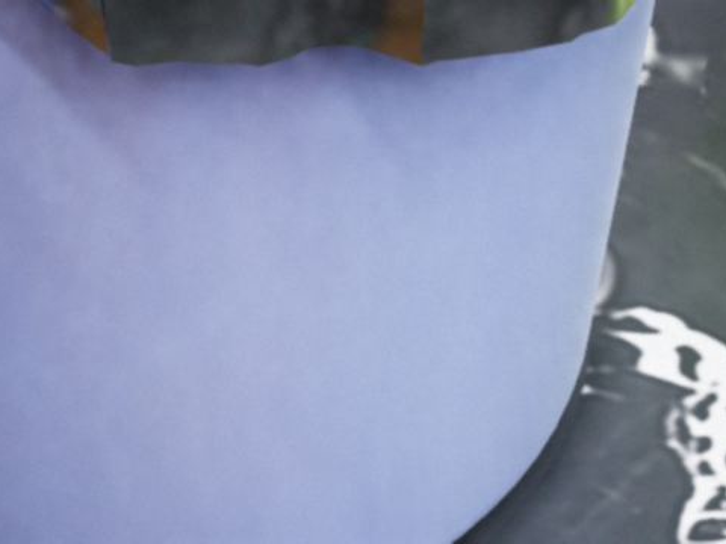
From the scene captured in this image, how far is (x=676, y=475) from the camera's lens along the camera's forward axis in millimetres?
400

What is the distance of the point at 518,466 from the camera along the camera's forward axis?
1.270 ft

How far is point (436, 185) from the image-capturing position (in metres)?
0.31

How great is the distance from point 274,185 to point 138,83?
0.03m

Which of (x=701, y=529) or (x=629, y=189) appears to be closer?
(x=701, y=529)

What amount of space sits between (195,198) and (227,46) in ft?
0.12

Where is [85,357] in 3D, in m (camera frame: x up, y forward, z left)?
(-0.012, 0.307, 0.039)

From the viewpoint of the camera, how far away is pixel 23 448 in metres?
0.32

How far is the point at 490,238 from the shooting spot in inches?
12.96

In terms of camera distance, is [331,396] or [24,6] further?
[331,396]

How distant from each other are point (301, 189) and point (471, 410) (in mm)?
75

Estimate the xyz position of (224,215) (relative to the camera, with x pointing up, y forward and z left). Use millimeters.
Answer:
(8, 293, 19)

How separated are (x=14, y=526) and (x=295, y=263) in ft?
0.22

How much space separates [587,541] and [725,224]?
3.74 inches

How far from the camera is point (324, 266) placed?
0.31 m

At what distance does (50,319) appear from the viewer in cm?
30.1

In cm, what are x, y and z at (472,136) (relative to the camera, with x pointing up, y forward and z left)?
(1.9, 30.9, -1.6)

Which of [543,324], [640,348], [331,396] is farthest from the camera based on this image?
[640,348]

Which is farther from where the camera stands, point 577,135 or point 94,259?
point 577,135

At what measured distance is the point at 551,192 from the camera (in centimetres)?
33.8

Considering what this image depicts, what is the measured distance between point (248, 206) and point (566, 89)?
2.25 inches

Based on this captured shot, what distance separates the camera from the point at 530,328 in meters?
0.36

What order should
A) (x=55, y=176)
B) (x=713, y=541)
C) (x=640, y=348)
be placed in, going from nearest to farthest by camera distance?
(x=55, y=176) < (x=713, y=541) < (x=640, y=348)
